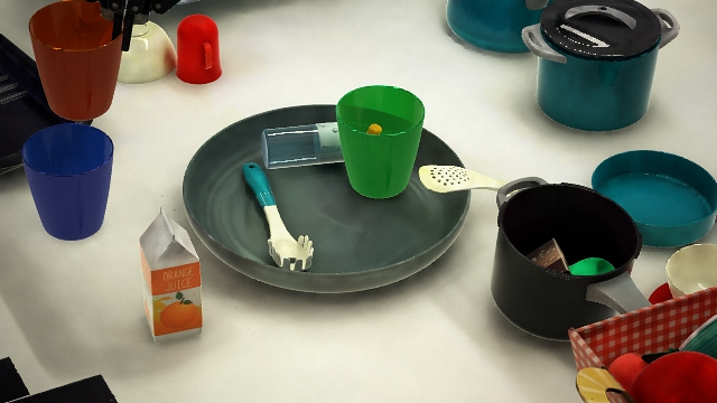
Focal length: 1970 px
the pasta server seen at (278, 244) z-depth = 1.68 m.
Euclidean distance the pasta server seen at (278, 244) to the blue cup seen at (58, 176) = 0.19 m.
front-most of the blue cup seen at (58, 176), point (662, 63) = The blue cup seen at (58, 176).
